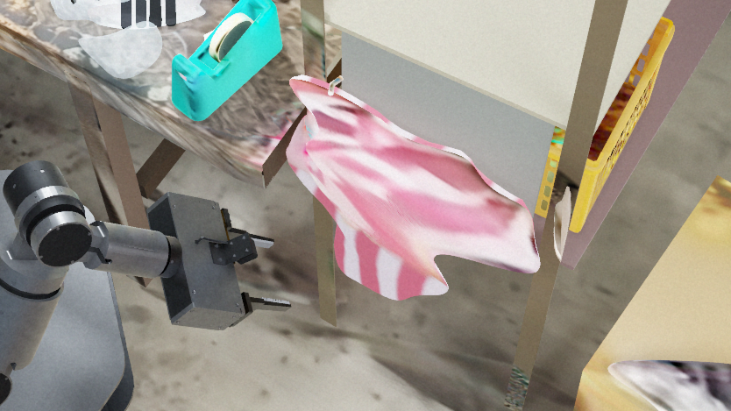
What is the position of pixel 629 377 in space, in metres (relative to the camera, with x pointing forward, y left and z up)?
(2.323, -0.408, -0.265)

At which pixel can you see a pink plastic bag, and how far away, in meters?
(435, 203), 2.250 meters

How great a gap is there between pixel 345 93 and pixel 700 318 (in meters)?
0.678

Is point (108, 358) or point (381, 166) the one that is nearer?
point (381, 166)

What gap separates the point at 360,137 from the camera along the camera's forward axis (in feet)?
7.364

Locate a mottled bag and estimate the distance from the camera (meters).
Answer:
(725,410), 2.278 meters

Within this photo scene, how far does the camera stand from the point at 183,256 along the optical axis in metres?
1.647

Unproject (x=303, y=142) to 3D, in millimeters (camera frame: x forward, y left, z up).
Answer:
(2370, 97, 99)

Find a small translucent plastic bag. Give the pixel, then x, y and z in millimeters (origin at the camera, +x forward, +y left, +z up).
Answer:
(141,49), at (2402, 356, 248)

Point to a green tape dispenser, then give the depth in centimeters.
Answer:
[259, 24], 232.7 centimeters

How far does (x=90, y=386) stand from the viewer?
259.0 cm

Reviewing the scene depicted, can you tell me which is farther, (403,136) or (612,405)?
(612,405)

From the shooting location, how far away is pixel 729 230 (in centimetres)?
246.4

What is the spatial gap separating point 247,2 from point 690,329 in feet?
2.842

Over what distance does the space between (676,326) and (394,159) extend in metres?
0.539

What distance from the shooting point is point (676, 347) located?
2.371 meters

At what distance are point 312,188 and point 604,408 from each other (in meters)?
0.587

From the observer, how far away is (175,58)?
2.290 m

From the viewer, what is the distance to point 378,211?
2.283 m

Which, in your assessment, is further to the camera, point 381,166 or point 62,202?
point 381,166

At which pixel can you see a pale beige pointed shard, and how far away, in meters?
(560, 225), 2.109 meters

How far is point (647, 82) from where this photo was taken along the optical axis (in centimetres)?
228.2
